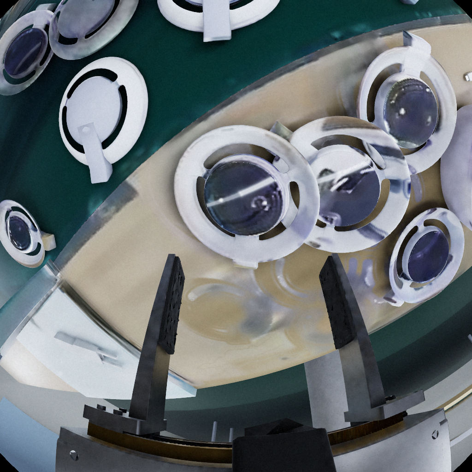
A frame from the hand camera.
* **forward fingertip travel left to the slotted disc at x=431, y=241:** 58 mm
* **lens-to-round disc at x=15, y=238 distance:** 250 mm
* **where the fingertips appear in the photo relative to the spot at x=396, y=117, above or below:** below
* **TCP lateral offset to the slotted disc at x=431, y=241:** right: 236 mm
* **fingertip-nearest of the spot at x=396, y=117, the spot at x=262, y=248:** the spot at x=262, y=248
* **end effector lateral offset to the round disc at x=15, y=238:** left: 399 mm
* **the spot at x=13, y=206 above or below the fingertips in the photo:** above
